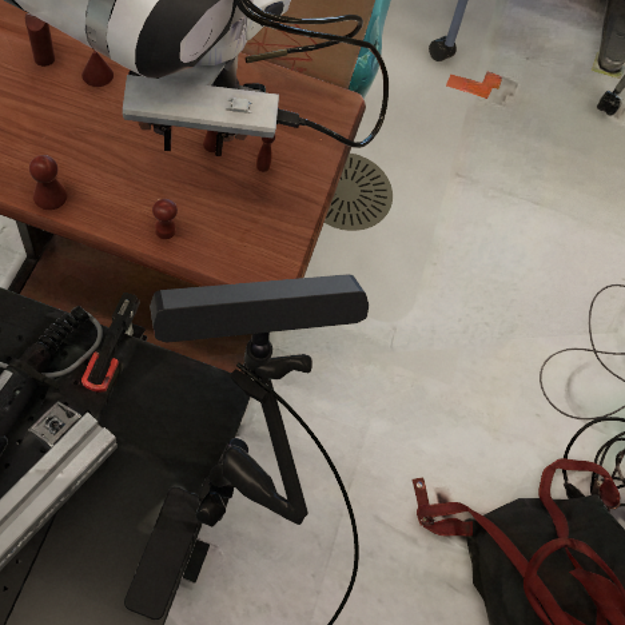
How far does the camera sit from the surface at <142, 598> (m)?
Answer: In this image, the depth of the surface at <142, 598> is roughly 0.780 m.
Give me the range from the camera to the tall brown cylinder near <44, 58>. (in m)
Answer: Looking through the camera, the tall brown cylinder near <44, 58> is about 0.990 m away.
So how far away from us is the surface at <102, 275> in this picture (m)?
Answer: The scene depth at the surface at <102, 275> is 1.655 m.
